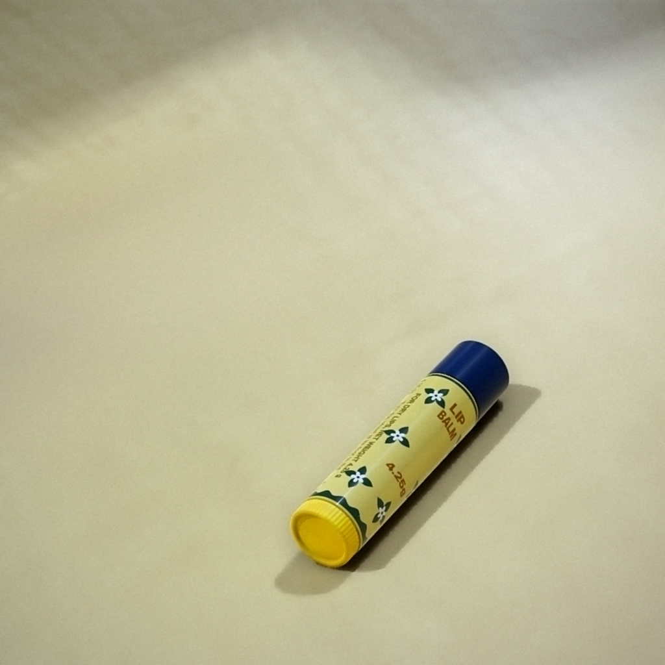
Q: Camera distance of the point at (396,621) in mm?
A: Around 566 mm
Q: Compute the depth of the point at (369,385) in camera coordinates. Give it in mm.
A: Around 645 mm
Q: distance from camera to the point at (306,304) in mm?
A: Around 683 mm
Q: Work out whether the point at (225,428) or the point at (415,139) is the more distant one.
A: The point at (415,139)
